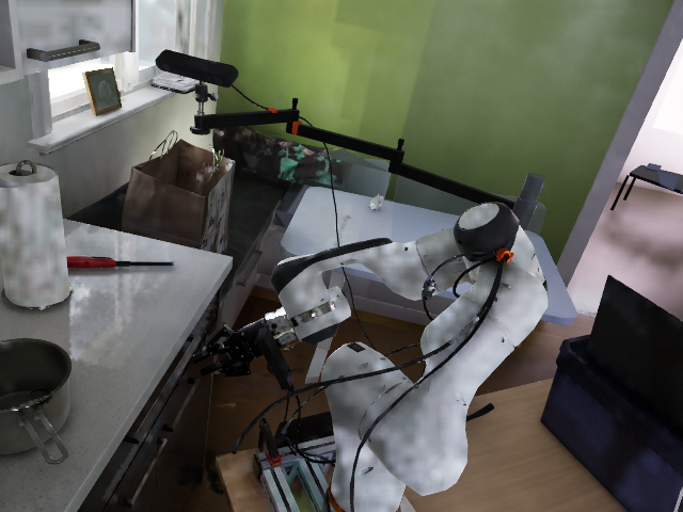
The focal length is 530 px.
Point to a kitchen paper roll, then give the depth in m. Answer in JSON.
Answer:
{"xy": [38, 229], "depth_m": 1.052}

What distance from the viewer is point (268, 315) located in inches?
45.46

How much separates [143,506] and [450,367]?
88.4cm

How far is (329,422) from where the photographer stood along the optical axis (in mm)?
1195

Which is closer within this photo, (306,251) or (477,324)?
(477,324)

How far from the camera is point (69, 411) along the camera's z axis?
0.91 meters

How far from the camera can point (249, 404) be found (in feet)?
7.36

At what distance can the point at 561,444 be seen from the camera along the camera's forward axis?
1.31 meters

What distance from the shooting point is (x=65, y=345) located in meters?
1.05

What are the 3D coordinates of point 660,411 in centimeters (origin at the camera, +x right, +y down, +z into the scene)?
(65.4, 31.9, 111.1)

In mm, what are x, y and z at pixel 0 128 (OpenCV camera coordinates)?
(-902, -337, 1380)

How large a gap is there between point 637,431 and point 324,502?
686mm

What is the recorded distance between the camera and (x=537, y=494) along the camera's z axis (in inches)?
45.89

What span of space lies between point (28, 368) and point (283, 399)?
0.55 m

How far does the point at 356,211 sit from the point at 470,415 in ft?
4.04

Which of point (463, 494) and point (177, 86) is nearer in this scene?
point (463, 494)

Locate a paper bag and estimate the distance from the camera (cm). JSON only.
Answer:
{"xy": [179, 200], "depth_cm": 160.6}

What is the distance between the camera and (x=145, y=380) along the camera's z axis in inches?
39.69

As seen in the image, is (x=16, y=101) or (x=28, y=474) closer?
(x=28, y=474)

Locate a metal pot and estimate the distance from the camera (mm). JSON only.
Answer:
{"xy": [24, 371], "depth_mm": 920}
